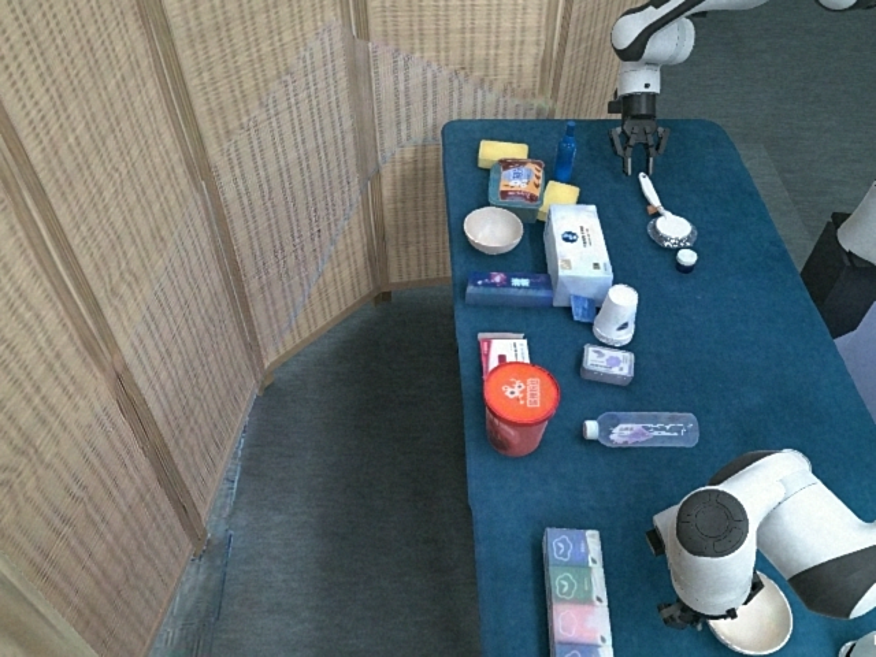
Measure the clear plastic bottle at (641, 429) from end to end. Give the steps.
Actual size ≈ 16.6 cm
Edge pixels: (595, 429), (699, 429)
Apparent size = 699 - 595 = 104 px
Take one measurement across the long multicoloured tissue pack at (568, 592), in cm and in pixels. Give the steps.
Actual size ≈ 8.2 cm
Edge pixels: (546, 594), (606, 590)
Apparent size = √((606 - 546)² + (594 - 590)²) = 60 px
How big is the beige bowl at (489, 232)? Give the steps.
Actual size ≈ 11.8 cm
Edge pixels: (464, 230), (522, 230)
Apparent size = 522 - 464 = 58 px
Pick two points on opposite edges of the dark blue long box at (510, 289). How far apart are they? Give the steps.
Actual size ≈ 16.3 cm
Edge pixels: (466, 288), (552, 290)
Apparent size = √((552 - 466)² + (290 - 288)²) = 86 px
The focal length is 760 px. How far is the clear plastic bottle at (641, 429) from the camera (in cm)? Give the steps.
Depth = focal length · actual size / apparent size = 760 · 16.6 / 104 = 121.3 cm
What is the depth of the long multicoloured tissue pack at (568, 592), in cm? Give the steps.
Depth = focal length · actual size / apparent size = 760 · 8.2 / 60 = 103.9 cm
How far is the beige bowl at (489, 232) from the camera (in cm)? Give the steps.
Depth = focal length · actual size / apparent size = 760 · 11.8 / 58 = 154.6 cm
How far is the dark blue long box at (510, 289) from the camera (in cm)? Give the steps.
Depth = focal length · actual size / apparent size = 760 · 16.3 / 86 = 144.0 cm
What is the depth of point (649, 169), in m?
1.70
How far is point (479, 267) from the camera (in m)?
1.54
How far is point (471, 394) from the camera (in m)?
1.33
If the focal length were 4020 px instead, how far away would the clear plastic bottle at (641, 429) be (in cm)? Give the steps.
Depth = focal length · actual size / apparent size = 4020 · 16.6 / 104 = 641.7 cm
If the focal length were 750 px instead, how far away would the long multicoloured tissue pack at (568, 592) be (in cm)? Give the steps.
Depth = focal length · actual size / apparent size = 750 · 8.2 / 60 = 102.5 cm
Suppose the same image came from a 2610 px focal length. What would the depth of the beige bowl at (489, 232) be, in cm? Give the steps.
Depth = focal length · actual size / apparent size = 2610 · 11.8 / 58 = 531.0 cm
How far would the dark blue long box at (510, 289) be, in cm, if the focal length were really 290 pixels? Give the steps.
Depth = focal length · actual size / apparent size = 290 · 16.3 / 86 = 55.0 cm
